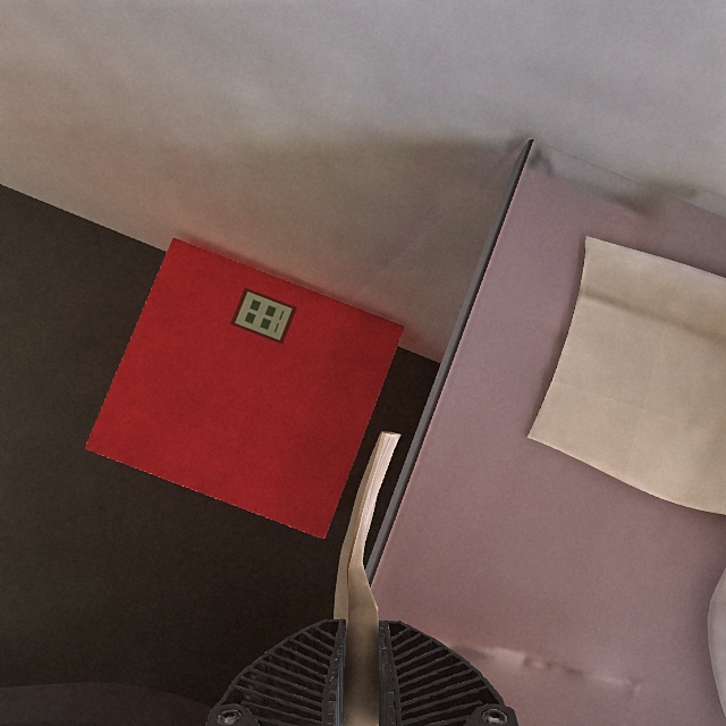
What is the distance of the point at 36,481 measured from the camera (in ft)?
3.359

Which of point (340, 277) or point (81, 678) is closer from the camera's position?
point (340, 277)

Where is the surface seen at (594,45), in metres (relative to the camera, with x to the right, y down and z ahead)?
(0.087, -0.118, 0.264)

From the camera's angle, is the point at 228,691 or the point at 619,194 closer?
the point at 228,691

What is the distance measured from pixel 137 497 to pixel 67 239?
398 mm

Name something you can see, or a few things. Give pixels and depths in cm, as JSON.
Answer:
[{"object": "red box", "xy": [244, 347], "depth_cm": 87.0}]

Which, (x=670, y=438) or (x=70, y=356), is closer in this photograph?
(x=670, y=438)

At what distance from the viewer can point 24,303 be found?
104.6 centimetres

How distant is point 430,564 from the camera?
12.72 inches

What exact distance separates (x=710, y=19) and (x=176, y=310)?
72.7cm

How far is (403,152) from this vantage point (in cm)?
41.6

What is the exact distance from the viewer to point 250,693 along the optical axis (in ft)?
0.519

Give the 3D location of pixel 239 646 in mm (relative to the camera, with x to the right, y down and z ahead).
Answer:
(-177, 408, 1018)

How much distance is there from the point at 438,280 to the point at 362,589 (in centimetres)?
46.8

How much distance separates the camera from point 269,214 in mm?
654

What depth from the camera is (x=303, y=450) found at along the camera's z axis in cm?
86.3

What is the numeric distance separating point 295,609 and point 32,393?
0.498 m

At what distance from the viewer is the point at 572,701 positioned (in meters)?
0.321
